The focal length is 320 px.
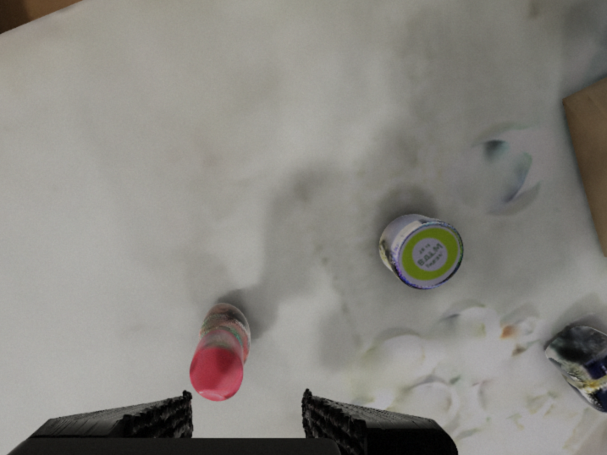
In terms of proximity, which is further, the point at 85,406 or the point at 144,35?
the point at 85,406

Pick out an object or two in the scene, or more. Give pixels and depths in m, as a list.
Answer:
- pink capped bottle (239,324): 0.185 m

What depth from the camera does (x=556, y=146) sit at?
0.221 m

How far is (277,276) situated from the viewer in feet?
0.687

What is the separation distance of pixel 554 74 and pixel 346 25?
128mm

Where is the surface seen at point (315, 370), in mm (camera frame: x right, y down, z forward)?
(5, 101, 231)

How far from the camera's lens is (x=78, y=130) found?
16.7cm

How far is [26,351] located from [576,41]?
39.4 centimetres

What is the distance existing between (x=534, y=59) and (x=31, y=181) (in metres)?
0.307

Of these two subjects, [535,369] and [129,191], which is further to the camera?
[535,369]

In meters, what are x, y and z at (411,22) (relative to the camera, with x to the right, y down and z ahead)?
(0.059, -0.116, 0.188)

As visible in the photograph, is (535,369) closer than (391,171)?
No

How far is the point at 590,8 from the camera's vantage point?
20.4cm

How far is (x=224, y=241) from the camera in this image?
7.79 inches

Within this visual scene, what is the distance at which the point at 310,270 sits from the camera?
212mm

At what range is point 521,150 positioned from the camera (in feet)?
0.714

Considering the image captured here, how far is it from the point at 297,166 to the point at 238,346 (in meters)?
0.110

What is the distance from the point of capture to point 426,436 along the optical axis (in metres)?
0.077
